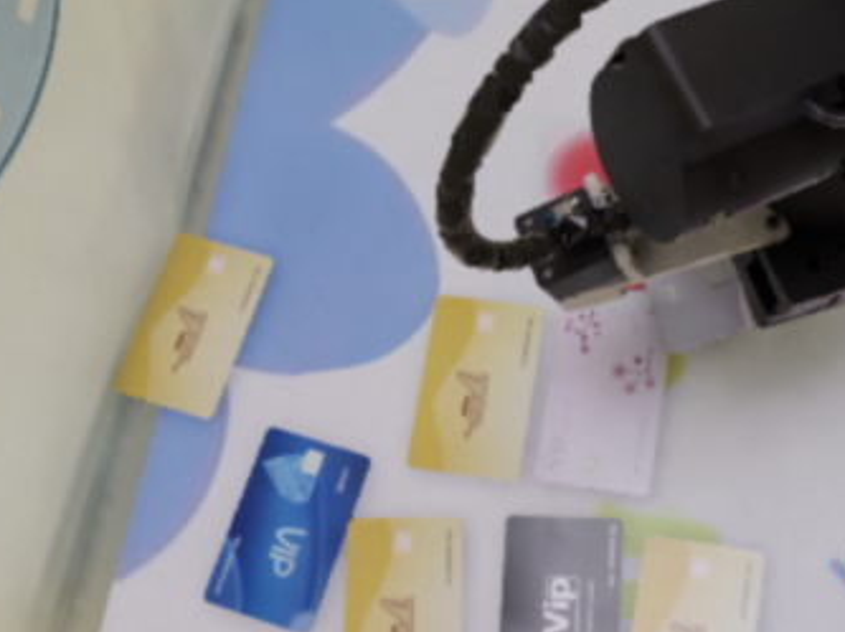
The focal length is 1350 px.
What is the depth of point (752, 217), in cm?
49.5
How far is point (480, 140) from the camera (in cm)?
33.2
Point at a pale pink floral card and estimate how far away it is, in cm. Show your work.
Location: (610, 425)
Edge pixels: (590, 487), (615, 312)
Apparent size = √((615 − 590)² + (487 − 312)²) = 177 px
True size ≈ 8.4 cm
Distance = focal length × true size / apparent size = 1350 × 8.4 / 177 = 64.1 cm
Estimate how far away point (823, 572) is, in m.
0.60
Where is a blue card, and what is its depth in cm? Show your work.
Location: (282, 501)
Edge pixels: (255, 619), (318, 441)
Apparent size = √((318 − 255)² + (619 − 441)²) = 189 px
True size ≈ 8.6 cm
Distance = focal length × true size / apparent size = 1350 × 8.6 / 189 = 61.4 cm
